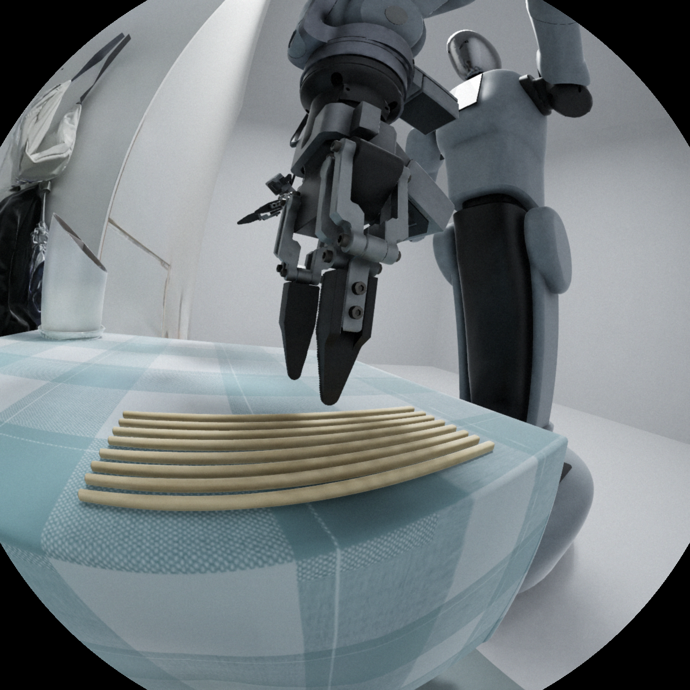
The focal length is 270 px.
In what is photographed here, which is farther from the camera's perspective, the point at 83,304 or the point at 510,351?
the point at 510,351

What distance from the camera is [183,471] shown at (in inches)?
3.15

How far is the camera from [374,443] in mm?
134

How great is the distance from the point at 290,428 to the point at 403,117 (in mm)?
254

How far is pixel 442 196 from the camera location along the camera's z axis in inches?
5.93

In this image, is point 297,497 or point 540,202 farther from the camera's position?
point 540,202

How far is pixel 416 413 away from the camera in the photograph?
192 mm

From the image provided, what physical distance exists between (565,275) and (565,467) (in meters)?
0.396

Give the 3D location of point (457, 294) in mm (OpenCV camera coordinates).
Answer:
(235, -105, 534)

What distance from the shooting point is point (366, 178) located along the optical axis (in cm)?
10.4

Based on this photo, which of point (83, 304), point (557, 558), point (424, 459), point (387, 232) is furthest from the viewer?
point (557, 558)

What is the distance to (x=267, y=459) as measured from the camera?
10.6 centimetres

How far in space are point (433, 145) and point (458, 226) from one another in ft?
1.079

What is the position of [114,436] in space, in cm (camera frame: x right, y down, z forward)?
(-9.9, 4.0, 8.4)

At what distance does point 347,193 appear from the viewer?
0.314 ft

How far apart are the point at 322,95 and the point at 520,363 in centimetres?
49.2

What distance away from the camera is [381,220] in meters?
0.120
